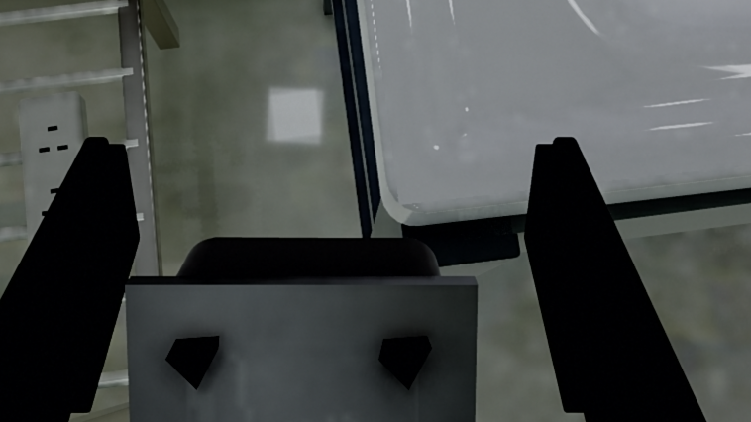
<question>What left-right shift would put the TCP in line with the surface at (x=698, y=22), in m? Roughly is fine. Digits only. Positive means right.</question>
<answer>+0.12</answer>
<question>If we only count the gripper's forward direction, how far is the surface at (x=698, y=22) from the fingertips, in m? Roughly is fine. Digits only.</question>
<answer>0.15</answer>
